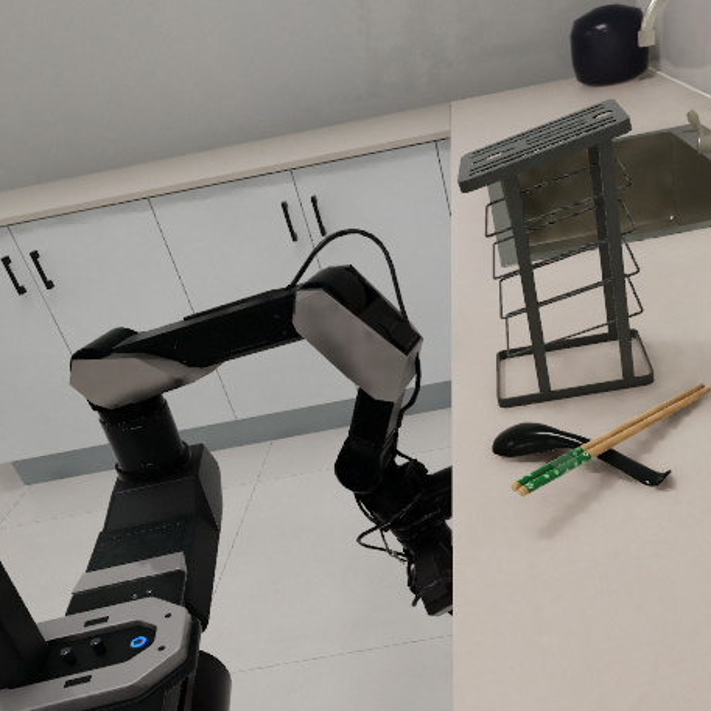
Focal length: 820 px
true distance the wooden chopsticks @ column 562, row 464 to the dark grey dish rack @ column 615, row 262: 19 centimeters
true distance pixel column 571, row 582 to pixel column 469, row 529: 10 centimeters
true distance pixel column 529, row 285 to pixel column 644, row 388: 14 centimeters
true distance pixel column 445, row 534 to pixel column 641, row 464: 44 centimeters
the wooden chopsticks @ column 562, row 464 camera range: 55 centimeters
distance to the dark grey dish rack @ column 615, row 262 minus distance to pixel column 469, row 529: 9 centimeters
